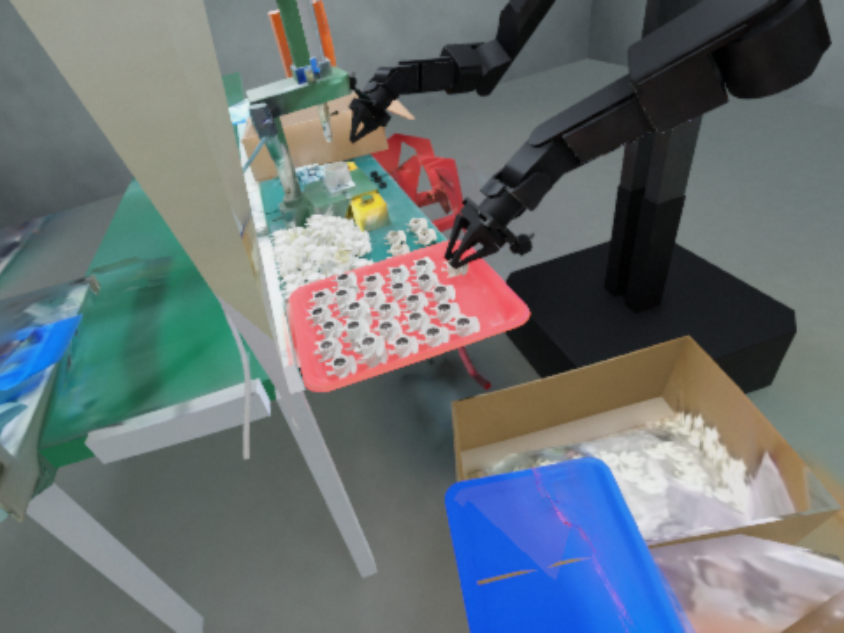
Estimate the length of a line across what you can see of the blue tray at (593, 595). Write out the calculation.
Actual size ≈ 27.9 cm
Edge pixels: (460, 579), (645, 542)
Size in pixels = √((645 − 460)² + (579 − 542)²) = 189 px
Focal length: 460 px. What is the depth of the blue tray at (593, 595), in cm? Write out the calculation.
Distance = focal length × actual size / size in pixels = 460 × 27.9 / 189 = 67.9 cm
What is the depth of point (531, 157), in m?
0.707
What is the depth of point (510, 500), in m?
0.788
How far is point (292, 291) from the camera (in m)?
0.862
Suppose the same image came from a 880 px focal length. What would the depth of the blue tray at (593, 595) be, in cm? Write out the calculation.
Distance = focal length × actual size / size in pixels = 880 × 27.9 / 189 = 129.9 cm
